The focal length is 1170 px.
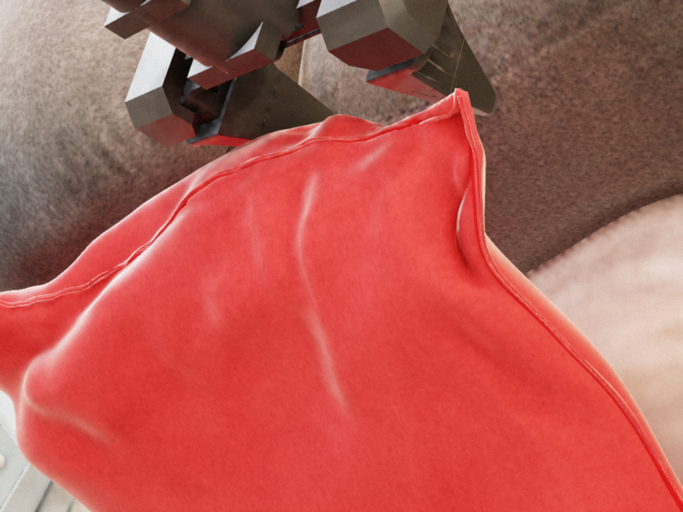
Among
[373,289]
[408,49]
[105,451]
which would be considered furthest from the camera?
[105,451]

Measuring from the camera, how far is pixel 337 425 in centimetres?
50.4

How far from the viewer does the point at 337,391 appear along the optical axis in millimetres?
493

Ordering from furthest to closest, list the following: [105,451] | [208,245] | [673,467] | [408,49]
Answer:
[105,451]
[673,467]
[208,245]
[408,49]

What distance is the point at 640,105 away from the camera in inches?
21.56

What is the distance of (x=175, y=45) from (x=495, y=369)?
0.179 meters

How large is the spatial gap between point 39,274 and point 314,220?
28.3 cm

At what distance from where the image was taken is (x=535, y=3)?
1.751 feet

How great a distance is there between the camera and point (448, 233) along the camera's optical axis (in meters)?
0.432

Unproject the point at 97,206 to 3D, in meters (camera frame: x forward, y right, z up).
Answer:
(0.633, -0.132, 0.027)

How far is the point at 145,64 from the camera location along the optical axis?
21.15 inches

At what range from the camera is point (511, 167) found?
59.9cm

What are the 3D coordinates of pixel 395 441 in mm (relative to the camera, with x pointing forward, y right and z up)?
(484, 22, -77)

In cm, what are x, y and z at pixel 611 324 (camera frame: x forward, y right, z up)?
(54.8, 12.7, -3.2)

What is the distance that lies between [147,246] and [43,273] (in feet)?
0.503

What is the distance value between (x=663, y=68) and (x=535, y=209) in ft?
0.399

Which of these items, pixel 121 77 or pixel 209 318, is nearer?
pixel 209 318

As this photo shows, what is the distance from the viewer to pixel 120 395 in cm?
56.4

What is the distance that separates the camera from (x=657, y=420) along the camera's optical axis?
1.762 feet

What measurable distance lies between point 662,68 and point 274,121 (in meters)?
0.178

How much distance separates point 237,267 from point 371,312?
7.3 centimetres

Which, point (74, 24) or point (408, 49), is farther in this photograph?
point (74, 24)

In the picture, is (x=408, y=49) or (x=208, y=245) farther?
(x=208, y=245)
